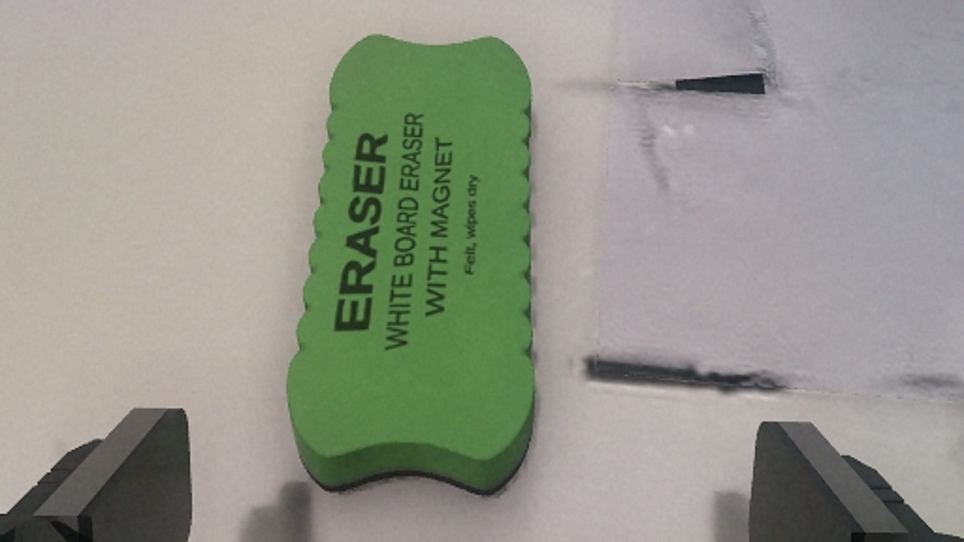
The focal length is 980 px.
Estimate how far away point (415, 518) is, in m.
0.21
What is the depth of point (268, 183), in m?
0.26
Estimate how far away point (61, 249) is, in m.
0.25
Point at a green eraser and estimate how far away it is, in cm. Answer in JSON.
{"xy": [407, 230], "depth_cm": 23.3}
